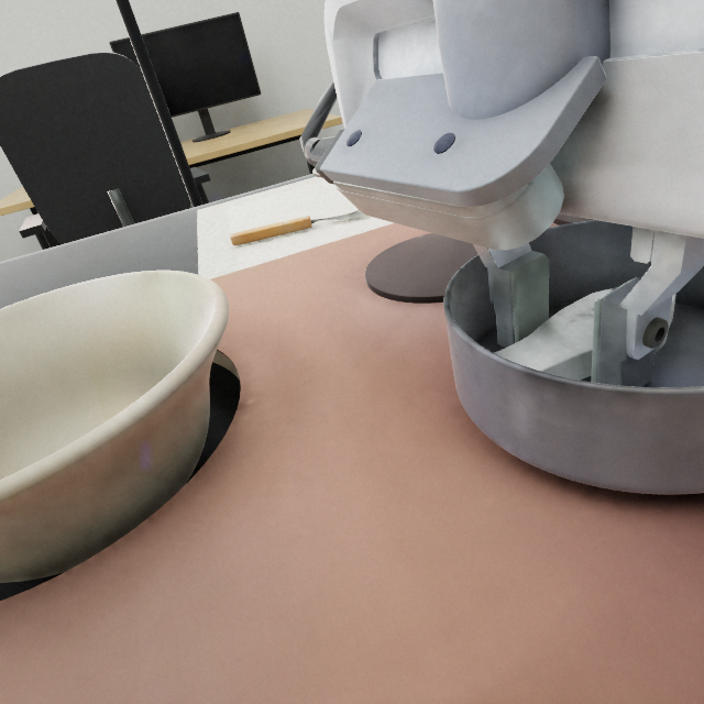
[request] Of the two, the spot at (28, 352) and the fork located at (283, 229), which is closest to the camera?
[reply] the spot at (28, 352)
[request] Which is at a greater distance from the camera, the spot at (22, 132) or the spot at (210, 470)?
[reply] the spot at (22, 132)
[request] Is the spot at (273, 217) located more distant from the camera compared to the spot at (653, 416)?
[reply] yes
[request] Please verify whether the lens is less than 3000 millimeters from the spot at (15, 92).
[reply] yes
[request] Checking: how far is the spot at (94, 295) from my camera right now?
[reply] 281 millimeters
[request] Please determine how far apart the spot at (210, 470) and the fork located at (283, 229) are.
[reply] 412 millimeters
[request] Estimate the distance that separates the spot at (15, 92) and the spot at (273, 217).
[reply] 1220 millimeters
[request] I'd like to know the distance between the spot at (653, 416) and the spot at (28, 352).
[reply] 292 millimeters
